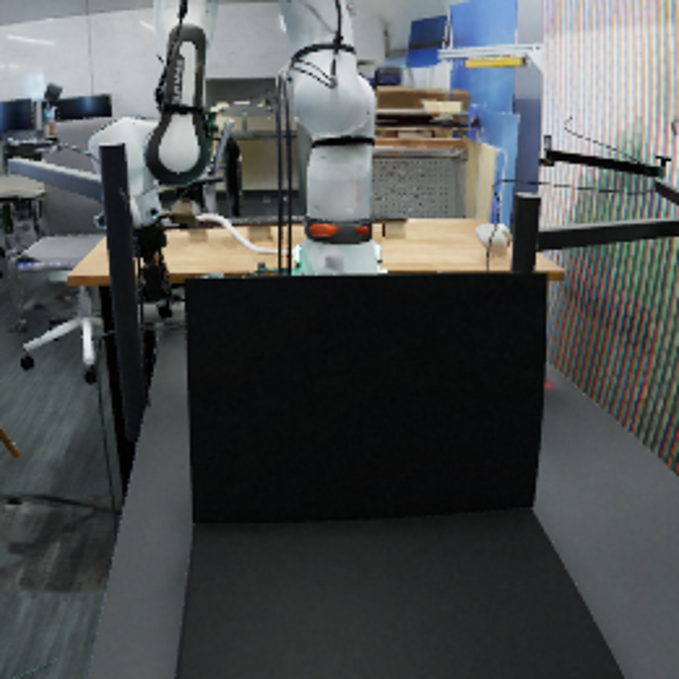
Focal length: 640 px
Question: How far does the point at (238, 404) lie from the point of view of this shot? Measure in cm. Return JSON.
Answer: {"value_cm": 56.5}

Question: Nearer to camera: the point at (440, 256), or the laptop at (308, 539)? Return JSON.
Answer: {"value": "laptop at (308, 539)"}

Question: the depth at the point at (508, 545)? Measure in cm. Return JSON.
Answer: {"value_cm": 56.9}

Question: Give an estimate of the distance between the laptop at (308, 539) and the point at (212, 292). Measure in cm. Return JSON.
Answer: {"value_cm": 24.0}

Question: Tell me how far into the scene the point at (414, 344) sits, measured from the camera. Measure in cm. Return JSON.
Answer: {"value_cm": 58.2}

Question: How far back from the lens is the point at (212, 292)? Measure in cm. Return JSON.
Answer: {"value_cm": 55.0}

